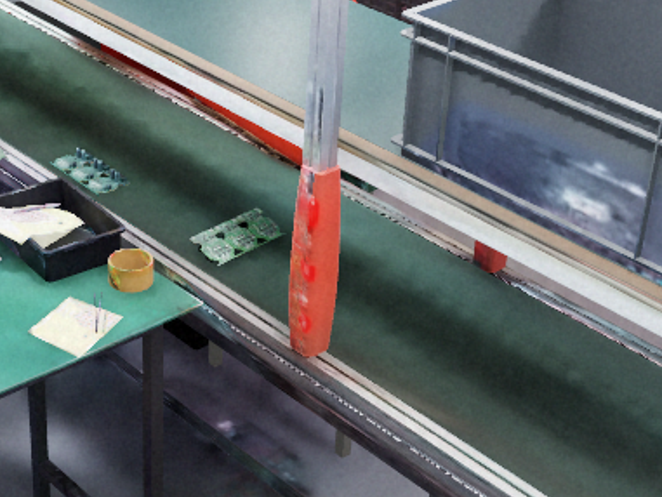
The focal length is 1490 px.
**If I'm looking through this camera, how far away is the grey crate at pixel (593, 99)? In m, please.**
2.00 metres

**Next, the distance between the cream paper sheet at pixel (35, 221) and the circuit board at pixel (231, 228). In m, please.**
0.38 metres

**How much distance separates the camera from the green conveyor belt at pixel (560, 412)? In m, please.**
2.45 metres

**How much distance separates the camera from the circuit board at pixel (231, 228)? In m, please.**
2.83 metres

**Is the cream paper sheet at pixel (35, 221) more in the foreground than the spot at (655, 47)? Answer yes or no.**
No

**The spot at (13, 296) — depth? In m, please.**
2.65 metres

